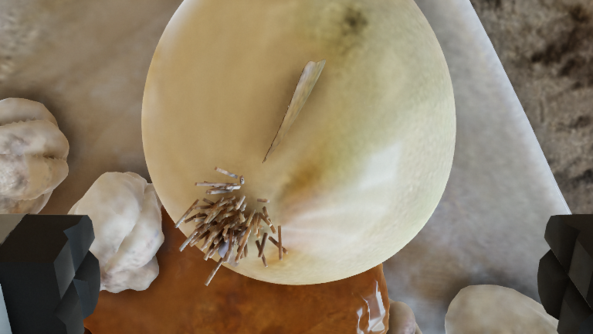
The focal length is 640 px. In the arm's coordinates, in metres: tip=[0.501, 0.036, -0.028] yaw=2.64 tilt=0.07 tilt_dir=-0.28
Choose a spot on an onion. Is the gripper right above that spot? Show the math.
Onion: pixel (289, 166)
Spot straight below the gripper: (324, 169)
Offset right in the picture ≈ -0.007 m
Offset up in the picture ≈ 0.002 m
Picture right, in the arm's axes = (cos(yaw), sin(yaw)) = (cos(2.64), sin(2.64)) = (-0.877, 0.481)
Picture up, in the arm's axes = (-sin(yaw), cos(yaw)) = (-0.481, -0.877)
Move = offset right × picture right + offset up × picture up = -0.007 × (-0.877, 0.481) + 0.002 × (-0.481, -0.877) = (0.005, -0.005) m
New position = tip + move = (0.501, 0.036) + (0.005, -0.005) = (0.506, 0.031) m
Length of the move = √(0.005² + (-0.005)²) = 0.007 m
Lined up (within 0.02 m)? 0.007 < 0.02, so yes
